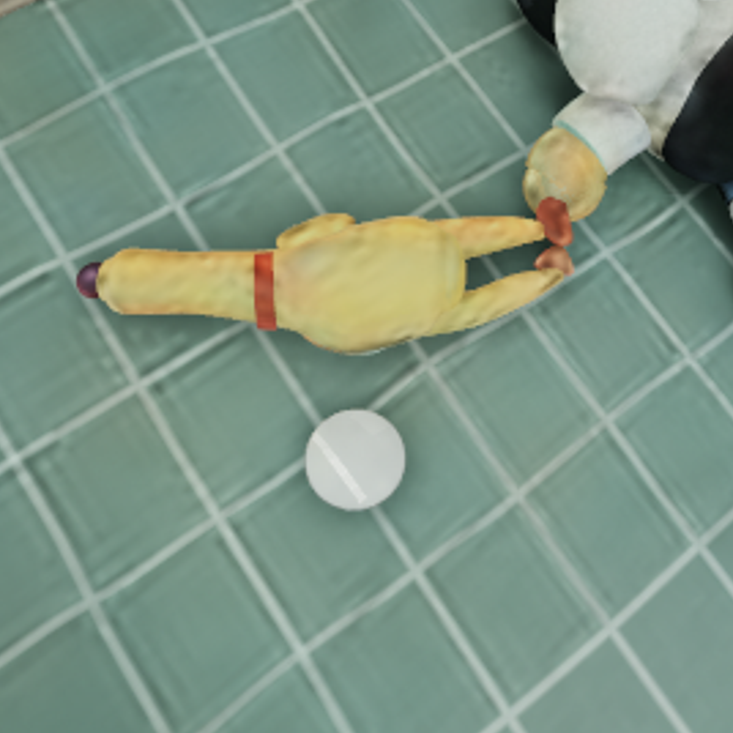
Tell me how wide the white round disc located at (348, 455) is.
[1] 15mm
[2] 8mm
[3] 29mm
[3] 29mm
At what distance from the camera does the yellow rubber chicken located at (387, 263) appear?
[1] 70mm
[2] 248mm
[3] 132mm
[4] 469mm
[2] 248mm
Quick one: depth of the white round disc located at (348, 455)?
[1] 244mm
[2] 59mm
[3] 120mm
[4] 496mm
[1] 244mm
